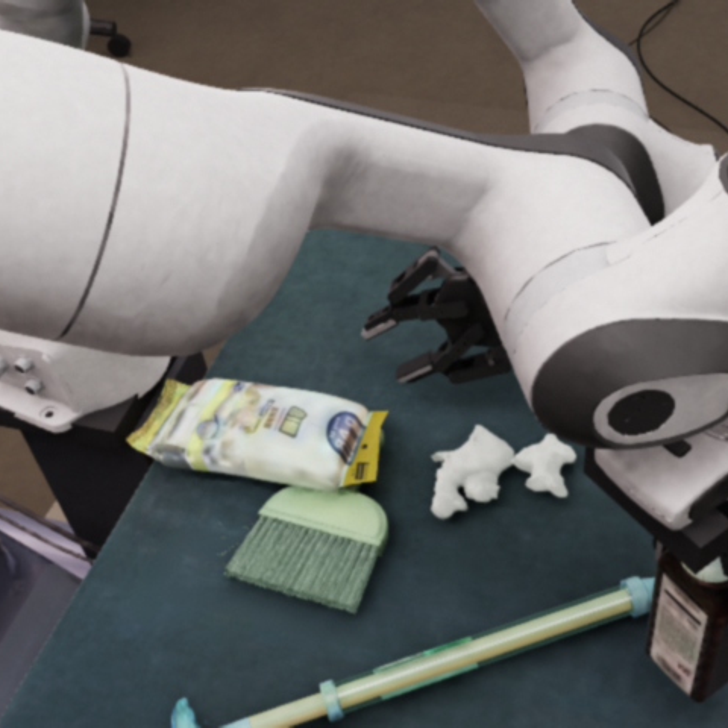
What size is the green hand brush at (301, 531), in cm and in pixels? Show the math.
Physical size ≈ 11.5 cm
Endpoints: (259, 519), (380, 555)
Size in the image = √((380 − 259)² + (555 − 519)²) = 126 px
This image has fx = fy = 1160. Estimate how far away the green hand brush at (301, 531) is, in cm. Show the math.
Distance = focal length × physical size / size in the image = 1160 × 11.5 / 126 = 105.9 cm
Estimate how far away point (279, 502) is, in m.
1.04
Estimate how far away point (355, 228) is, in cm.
57.8
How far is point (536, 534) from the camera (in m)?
1.02
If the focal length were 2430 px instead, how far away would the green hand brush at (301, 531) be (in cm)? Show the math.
Distance = focal length × physical size / size in the image = 2430 × 11.5 / 126 = 221.8 cm
